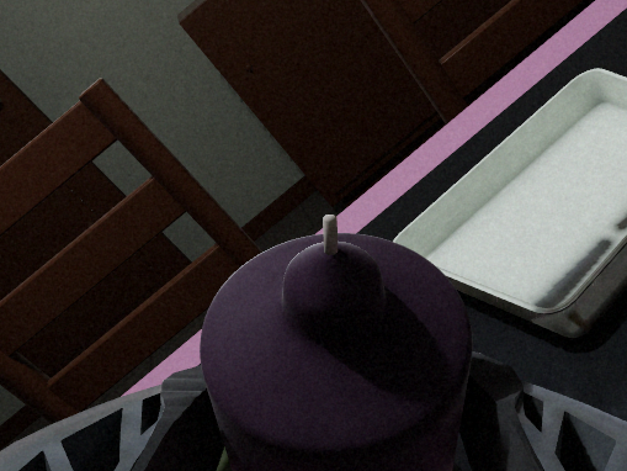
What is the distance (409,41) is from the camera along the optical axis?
0.89 meters

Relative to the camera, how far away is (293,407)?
8.6cm

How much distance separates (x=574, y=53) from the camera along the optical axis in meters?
0.53

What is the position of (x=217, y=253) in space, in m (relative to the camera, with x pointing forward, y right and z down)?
(0.951, -0.132, 0.024)

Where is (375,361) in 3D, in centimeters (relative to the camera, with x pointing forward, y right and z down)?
(8.8, 0.8, 1.6)

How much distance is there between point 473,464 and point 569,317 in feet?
0.72

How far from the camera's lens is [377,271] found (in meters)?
0.09

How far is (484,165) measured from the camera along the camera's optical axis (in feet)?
1.44

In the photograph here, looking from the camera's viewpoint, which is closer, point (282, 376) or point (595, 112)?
point (282, 376)

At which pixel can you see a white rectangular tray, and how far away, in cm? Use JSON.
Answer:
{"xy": [538, 208], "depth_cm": 40.6}

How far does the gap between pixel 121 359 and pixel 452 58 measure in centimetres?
63.0

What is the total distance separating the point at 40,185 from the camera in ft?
2.86

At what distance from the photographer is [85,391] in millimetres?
984

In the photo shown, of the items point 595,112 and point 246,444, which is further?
point 595,112

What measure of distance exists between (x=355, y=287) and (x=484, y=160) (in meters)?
0.37

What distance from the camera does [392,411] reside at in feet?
0.28

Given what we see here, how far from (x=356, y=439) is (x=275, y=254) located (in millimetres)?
33

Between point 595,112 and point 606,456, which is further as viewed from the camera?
point 595,112
